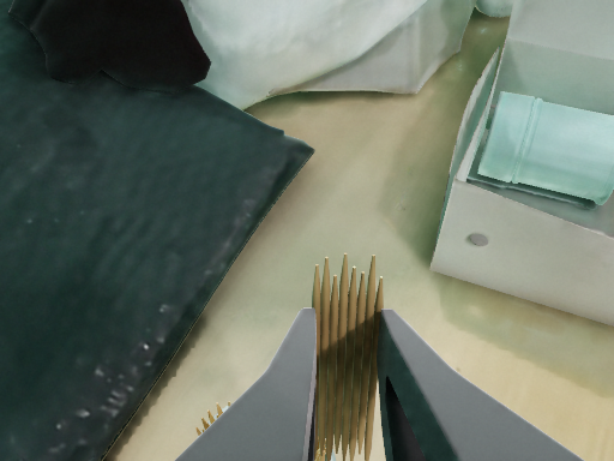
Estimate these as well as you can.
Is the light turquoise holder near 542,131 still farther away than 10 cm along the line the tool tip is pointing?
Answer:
Yes.
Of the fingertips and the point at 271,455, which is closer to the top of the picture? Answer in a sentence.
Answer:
The fingertips are nearer the top of the picture than the point at 271,455.
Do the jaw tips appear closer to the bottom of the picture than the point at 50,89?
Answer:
Yes.
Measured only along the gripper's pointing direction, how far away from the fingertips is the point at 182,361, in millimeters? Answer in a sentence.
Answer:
In the gripper's forward direction, the gap from the tips to the point at 182,361 measures 100 mm.
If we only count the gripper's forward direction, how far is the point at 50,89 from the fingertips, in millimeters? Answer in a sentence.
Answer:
Along where the gripper points, the separation between its tips and the point at 50,89 is 232 mm.
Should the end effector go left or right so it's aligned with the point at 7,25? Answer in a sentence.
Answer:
Relative to the end effector, the point at 7,25 falls on the left.
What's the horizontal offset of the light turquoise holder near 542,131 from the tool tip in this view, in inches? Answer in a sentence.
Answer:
In the left-right direction, the light turquoise holder near 542,131 is displaced from the claw by 4.5 in right.
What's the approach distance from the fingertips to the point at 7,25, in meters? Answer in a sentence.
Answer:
Along the gripper's pointing direction, the point at 7,25 lies ahead of the fingertips by 0.290 m.
